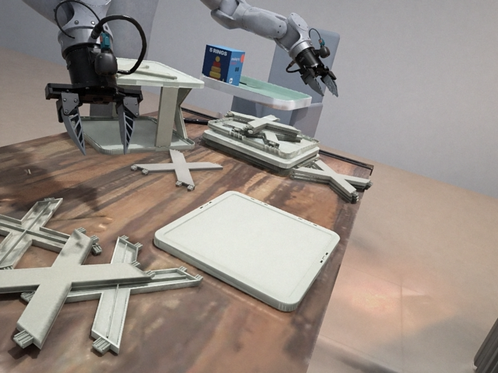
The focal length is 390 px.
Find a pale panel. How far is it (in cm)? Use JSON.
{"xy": [226, 251], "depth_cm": 60.0}
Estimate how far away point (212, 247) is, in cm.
60.2
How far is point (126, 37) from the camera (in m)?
1.076
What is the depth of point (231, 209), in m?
0.733
